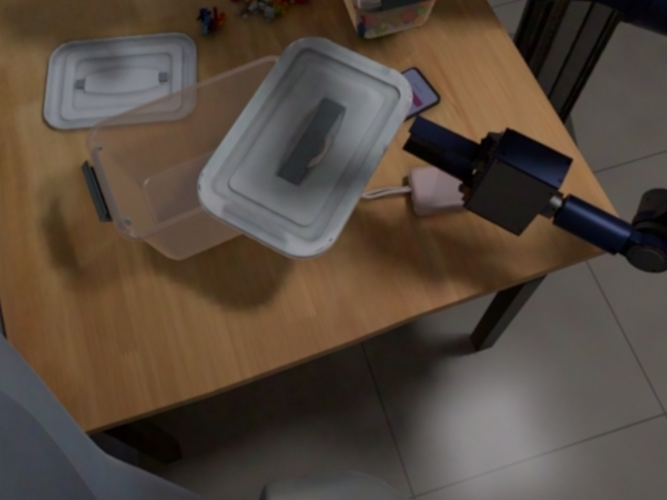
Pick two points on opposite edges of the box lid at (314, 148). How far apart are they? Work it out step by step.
Actual span ≈ 19.6 cm
Edge pixels: (244, 109), (369, 180)
Span in pixels = √((369 - 244)² + (180 - 109)²) = 144 px
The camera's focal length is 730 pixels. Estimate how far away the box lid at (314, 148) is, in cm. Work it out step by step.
Depth = focal length × actual span / span in pixels = 730 × 19.6 / 144 = 99.4 cm
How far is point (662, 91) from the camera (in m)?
2.037
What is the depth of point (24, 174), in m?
1.159
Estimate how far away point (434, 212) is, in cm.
108.3
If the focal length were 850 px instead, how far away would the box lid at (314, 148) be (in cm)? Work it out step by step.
Depth = focal length × actual span / span in pixels = 850 × 19.6 / 144 = 115.7 cm
